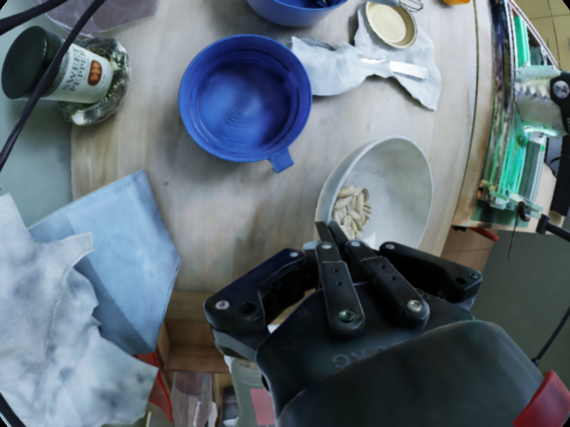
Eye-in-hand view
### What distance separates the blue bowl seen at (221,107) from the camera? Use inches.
That's 8.1 in.

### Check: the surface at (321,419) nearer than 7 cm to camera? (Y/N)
Y

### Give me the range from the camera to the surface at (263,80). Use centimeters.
Around 20.6 cm.

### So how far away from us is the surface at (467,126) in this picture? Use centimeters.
27.3 cm, roughly.

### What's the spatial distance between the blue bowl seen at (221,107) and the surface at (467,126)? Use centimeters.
They're about 34.1 cm apart.

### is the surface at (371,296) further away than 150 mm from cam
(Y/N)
N

